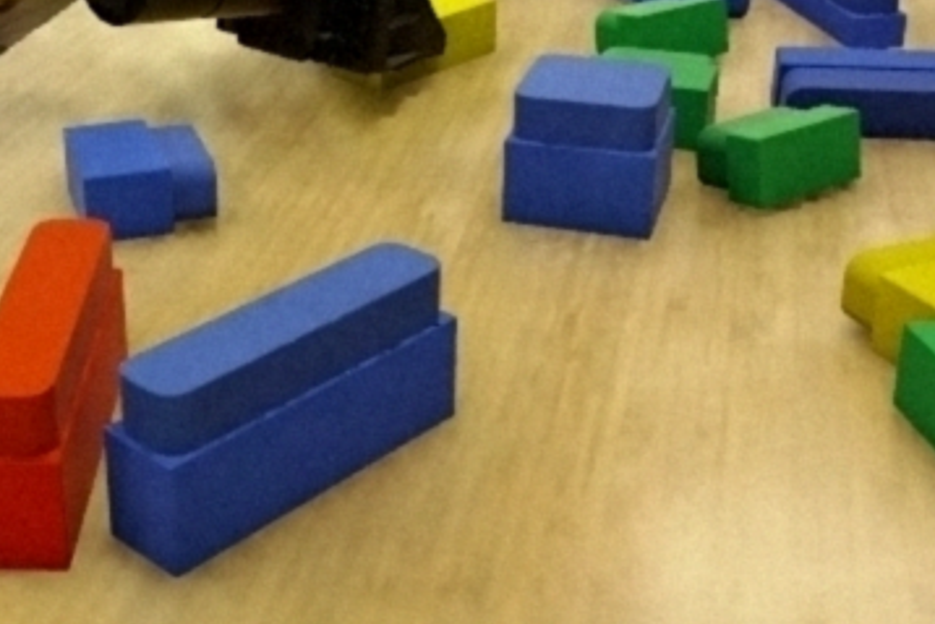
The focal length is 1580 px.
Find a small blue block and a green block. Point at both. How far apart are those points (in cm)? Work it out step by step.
Small blue block: at (126, 181), depth ≈ 67.3 cm
Green block: at (769, 152), depth ≈ 68.1 cm
Gap across the image ≈ 27.7 cm
Depth gap = 68.1 - 67.3 = 0.8 cm
Total distance = sqrt(gap across the image^2 + depth gap^2) = sqrt(27.7^2 + 0.8^2) = 27.7 cm
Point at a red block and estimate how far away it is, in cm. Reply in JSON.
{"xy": [71, 322], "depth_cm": 49.0}
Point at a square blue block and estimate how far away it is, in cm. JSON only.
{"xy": [612, 131], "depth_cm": 65.7}
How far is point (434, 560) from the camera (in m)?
0.468
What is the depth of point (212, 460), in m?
0.461
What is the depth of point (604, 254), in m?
0.655
